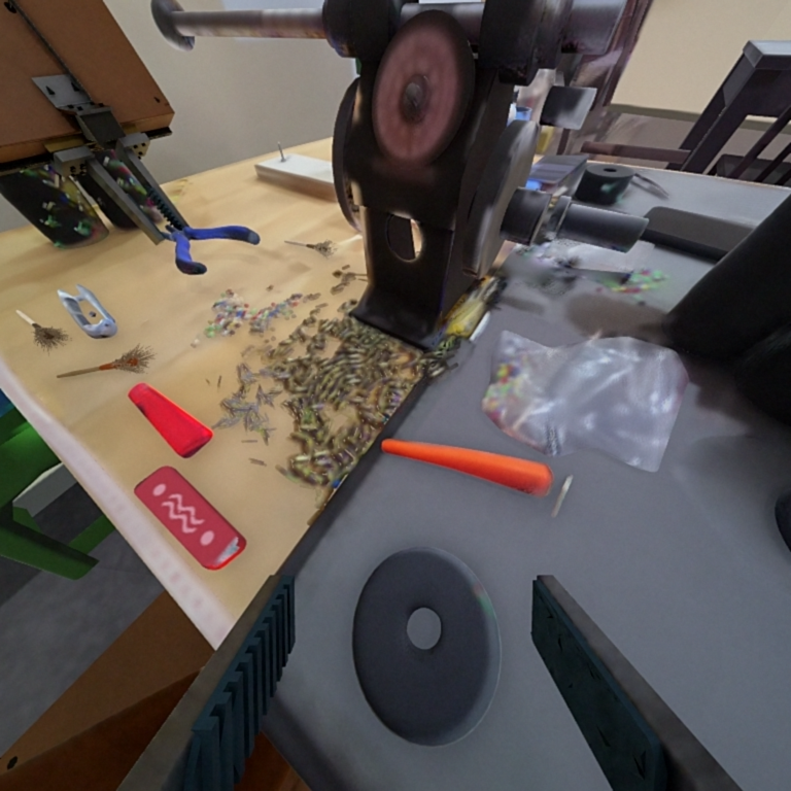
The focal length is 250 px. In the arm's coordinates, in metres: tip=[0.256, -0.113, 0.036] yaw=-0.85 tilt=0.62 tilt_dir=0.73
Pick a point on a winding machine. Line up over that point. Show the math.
Winding machine: at (450, 176)
Going straight down, the gripper lands at: (408, 599)
Gap right in the picture ≈ 0.025 m
Gap up in the picture ≈ 0.188 m
Picture right, in the arm's axes = (cos(yaw), sin(yaw)) = (cos(-0.85), sin(-0.85)) = (0.660, -0.751)
Picture up, in the arm's axes = (-sin(yaw), cos(yaw)) = (0.751, 0.660)
Move = gap right × picture right + gap up × picture up = 0.025 × (0.660, -0.751) + 0.188 × (0.751, 0.660) = (0.158, 0.105) m
Target = tip + move = (0.256, -0.113) + (0.158, 0.105) = (0.414, -0.008) m
Length of the move = √(0.158² + 0.105²) = 0.190 m
Already lined up (within 0.02 m)? 0.190 ≥ 0.02, so no
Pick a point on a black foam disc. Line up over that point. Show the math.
Black foam disc: at (453, 667)
Going straight down, the gripper lands at: (408, 599)
Gap right in the picture ≈ 0.017 m
Gap up in the picture ≈ -0.022 m
Picture right, in the arm's axes = (cos(yaw), sin(yaw)) = (cos(-0.85), sin(-0.85)) = (0.660, -0.751)
Picture up, in the arm's axes = (-sin(yaw), cos(yaw)) = (0.751, 0.660)
Move = gap right × picture right + gap up × picture up = 0.017 × (0.660, -0.751) + (-0.022) × (0.751, 0.660) = (-0.005, -0.027) m
Target = tip + move = (0.256, -0.113) + (-0.005, -0.027) = (0.251, -0.140) m
Length of the move = √((-0.005)² + (-0.027)²) = 0.027 m
Already lined up (within 0.02 m)? 0.027 ≥ 0.02, so no
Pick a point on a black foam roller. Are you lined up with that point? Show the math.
Black foam roller: at (727, 316)
Going straight down, the gripper lands at: (408, 599)
Gap right in the picture ≈ 0.218 m
Gap up in the picture ≈ 0.152 m
Picture right, in the arm's axes = (cos(yaw), sin(yaw)) = (cos(-0.85), sin(-0.85)) = (0.660, -0.751)
Picture up, in the arm's axes = (-sin(yaw), cos(yaw)) = (0.751, 0.660)
Move = gap right × picture right + gap up × picture up = 0.218 × (0.660, -0.751) + 0.152 × (0.751, 0.660) = (0.258, -0.063) m
Target = tip + move = (0.256, -0.113) + (0.258, -0.063) = (0.514, -0.176) m
Length of the move = √(0.258² + (-0.063)²) = 0.266 m
Lined up (within 0.02 m)? 0.266 ≥ 0.02, so no
